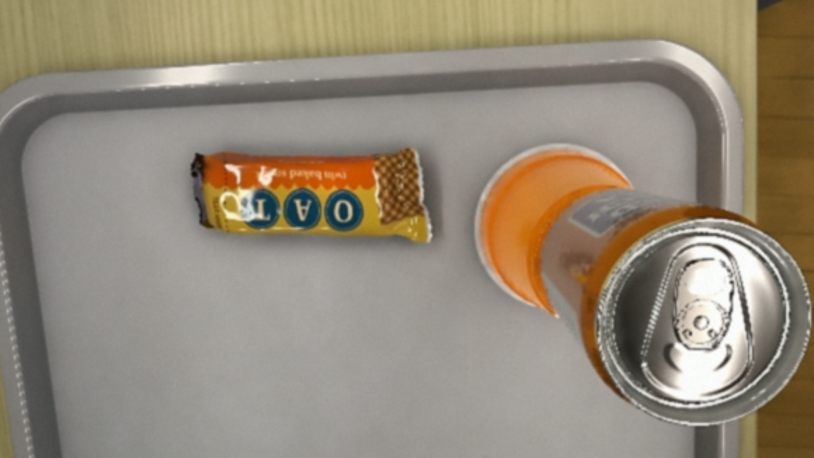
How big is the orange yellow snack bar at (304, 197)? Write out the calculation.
True span ≈ 12.5 cm
Edge pixels: (195, 200), (423, 195)
Span in pixels = √((423 - 195)² + (200 - 195)²) = 228 px
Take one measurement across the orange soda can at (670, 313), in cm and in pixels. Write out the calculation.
True span ≈ 5.5 cm
Edge pixels: (648, 414), (695, 203)
Span in pixels = √((695 - 648)² + (414 - 203)²) = 216 px
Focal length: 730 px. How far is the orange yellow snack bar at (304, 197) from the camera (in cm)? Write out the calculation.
Distance = focal length × true span / span in pixels = 730 × 12.5 / 228 = 40.0 cm
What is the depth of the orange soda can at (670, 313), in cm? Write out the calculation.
Distance = focal length × true span / span in pixels = 730 × 5.5 / 216 = 18.6 cm
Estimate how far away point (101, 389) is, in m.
0.427
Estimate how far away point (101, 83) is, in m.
0.383
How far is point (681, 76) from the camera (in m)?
0.381
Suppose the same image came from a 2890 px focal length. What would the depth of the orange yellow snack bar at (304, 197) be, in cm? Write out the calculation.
Distance = focal length × true span / span in pixels = 2890 × 12.5 / 228 = 158.4 cm
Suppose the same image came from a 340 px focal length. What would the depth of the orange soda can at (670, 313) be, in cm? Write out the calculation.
Distance = focal length × true span / span in pixels = 340 × 5.5 / 216 = 8.7 cm
